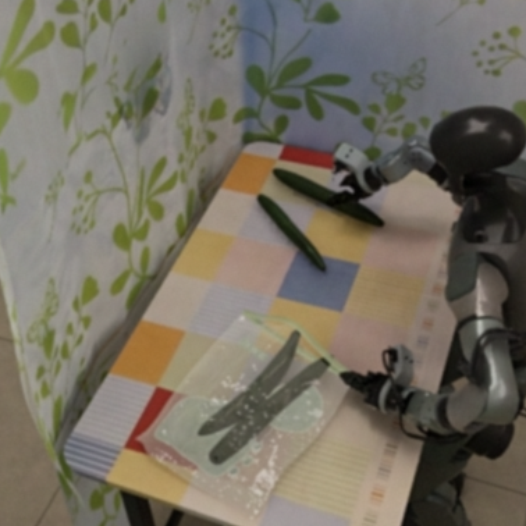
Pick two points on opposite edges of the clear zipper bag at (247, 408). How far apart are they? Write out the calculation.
Real size ~ 27.0 cm
Edge pixels: (193, 366), (303, 451)
Apparent size = sqrt((303 - 193)**2 + (451 - 366)**2) = 139 px
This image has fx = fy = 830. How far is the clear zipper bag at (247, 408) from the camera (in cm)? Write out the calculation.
Depth = focal length * real size / apparent size = 830 * 27.0 / 139 = 161.2 cm
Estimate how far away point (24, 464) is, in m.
2.36
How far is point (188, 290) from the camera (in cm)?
175.4
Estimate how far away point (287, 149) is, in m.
2.05
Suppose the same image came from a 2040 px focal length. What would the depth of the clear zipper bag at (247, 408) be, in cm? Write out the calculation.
Depth = focal length * real size / apparent size = 2040 * 27.0 / 139 = 396.3 cm
